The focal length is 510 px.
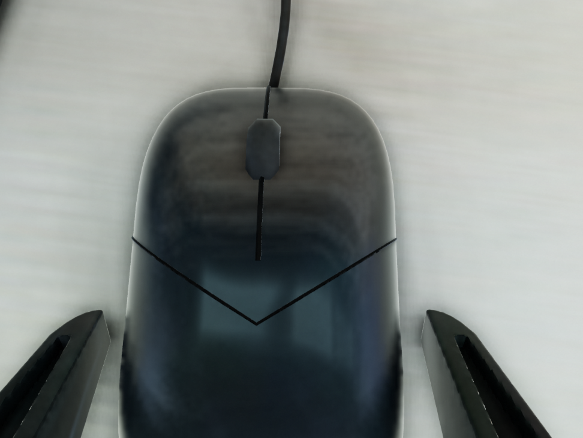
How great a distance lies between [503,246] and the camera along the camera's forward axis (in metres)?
0.115

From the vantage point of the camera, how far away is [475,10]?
0.123 m

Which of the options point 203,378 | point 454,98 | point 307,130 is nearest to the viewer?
point 203,378

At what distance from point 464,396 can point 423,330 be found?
0.081 feet

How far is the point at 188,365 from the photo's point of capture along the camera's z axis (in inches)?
3.12

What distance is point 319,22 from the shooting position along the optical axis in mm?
123

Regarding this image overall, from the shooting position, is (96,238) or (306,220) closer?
(306,220)

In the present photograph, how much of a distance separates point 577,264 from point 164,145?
0.304 feet

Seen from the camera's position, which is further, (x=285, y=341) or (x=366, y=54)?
(x=366, y=54)

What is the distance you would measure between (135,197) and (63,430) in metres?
0.050

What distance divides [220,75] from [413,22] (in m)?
0.048

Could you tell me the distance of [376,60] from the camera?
0.122 m

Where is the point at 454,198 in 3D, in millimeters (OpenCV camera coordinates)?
(37, -5, 117)

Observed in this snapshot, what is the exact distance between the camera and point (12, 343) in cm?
11.2

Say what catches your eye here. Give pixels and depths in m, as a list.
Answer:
- mouse cable [282,54]: 0.116 m
- black computer mouse [213,333]: 0.080 m

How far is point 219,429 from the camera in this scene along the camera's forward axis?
3.06 inches

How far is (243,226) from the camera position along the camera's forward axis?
85mm

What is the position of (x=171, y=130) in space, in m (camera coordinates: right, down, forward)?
(-0.024, -0.017, 0.101)
